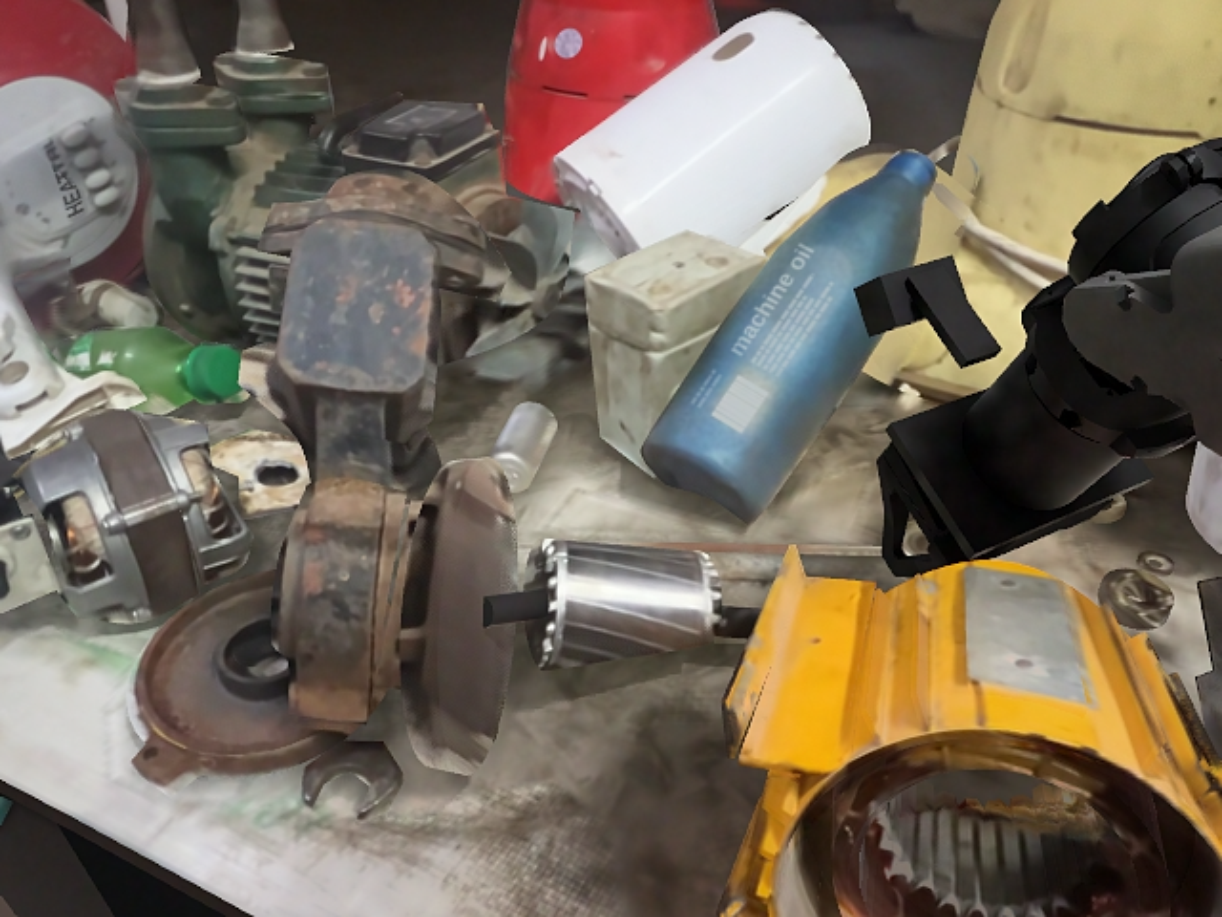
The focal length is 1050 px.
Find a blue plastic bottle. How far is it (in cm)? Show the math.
Location: (871, 232)
Edges: (739, 300), (855, 378)
Span in the image = √((855 - 739)² + (378 - 300)²) = 140 px
Physical span ≈ 8.0 cm
Depth = focal length × physical span / span in the image = 1050 × 8.0 / 140 = 60.0 cm
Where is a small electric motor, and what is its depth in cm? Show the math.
Location: (140, 507)
Edges: (126, 408), (126, 622)
Span in the image = 622 - 408 = 214 px
Physical span ≈ 10.9 cm
Depth = focal length × physical span / span in the image = 1050 × 10.9 / 214 = 53.5 cm
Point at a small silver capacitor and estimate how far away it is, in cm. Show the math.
Location: (514, 446)
Edges: (500, 435), (543, 457)
Span in the image = √((543 - 500)² + (457 - 435)²) = 48 px
Physical span ≈ 2.9 cm
Depth = focal length × physical span / span in the image = 1050 × 2.9 / 48 = 63.4 cm
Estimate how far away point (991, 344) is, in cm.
45.7
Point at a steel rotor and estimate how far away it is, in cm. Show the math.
Location: (625, 612)
Edges: (622, 544), (622, 659)
Span in the image = 659 - 544 = 115 px
Physical span ≈ 5.1 cm
Depth = focal length × physical span / span in the image = 1050 × 5.1 / 115 = 46.6 cm
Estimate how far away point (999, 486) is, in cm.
43.2
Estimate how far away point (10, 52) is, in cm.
75.5
